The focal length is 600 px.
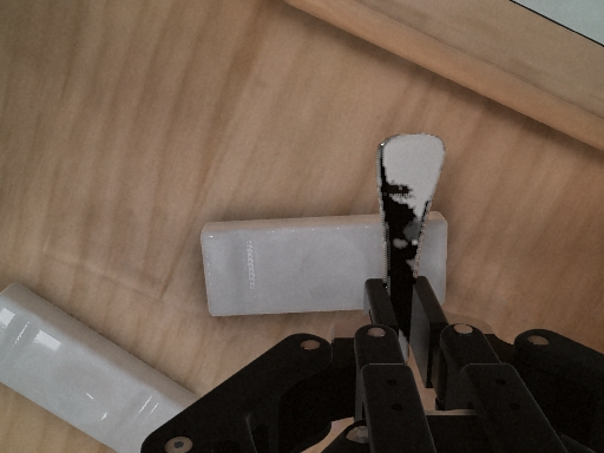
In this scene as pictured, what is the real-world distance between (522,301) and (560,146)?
0.223 ft

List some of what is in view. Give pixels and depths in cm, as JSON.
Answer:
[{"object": "white block", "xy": [251, 270], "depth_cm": 24.1}, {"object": "silver knife", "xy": [406, 209], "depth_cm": 18.7}]

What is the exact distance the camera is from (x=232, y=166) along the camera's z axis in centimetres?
24.5

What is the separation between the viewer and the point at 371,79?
23.7 centimetres

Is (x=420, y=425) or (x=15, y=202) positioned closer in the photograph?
(x=420, y=425)

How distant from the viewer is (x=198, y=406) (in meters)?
0.132

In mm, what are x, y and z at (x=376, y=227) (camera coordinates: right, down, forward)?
(29, 0, 235)

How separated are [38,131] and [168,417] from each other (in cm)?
13.0

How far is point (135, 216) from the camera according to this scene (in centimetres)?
25.0

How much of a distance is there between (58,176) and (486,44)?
176 millimetres

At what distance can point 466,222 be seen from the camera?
0.251 meters

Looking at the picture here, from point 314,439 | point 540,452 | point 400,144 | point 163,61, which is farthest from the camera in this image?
point 163,61

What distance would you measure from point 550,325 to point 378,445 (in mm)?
177

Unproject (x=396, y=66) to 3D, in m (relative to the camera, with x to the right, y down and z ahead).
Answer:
(0.037, -0.063, 0.235)

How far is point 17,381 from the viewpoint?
25.4 cm

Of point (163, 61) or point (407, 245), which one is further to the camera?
point (163, 61)

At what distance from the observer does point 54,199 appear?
248 millimetres

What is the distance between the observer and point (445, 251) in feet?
0.784
